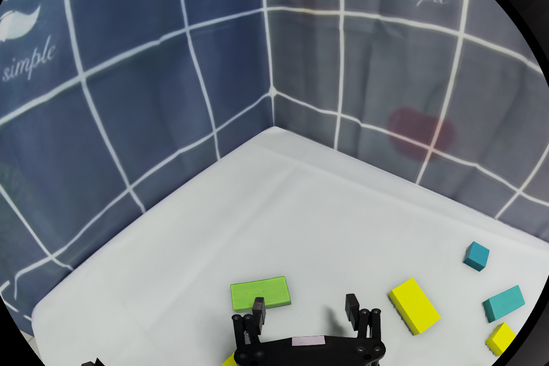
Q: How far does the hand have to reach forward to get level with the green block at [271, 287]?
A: 4.7 centimetres.
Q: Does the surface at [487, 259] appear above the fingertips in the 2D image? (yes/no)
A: Yes.
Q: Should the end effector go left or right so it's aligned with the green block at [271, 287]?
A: Left.
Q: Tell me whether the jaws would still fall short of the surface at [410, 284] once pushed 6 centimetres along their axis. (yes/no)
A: No.
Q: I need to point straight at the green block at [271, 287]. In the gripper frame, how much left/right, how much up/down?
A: Left: 3.3 centimetres and down: 1.3 centimetres.
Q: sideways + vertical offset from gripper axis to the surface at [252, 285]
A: Left: 5.3 centimetres and down: 1.2 centimetres.
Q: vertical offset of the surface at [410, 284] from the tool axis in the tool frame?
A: Down: 1.7 centimetres.
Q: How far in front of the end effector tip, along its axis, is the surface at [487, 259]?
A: 3.8 centimetres.
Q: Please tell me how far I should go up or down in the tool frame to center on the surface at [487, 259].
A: Down: 1.2 centimetres.
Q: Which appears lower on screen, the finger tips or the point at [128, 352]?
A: The point at [128, 352].
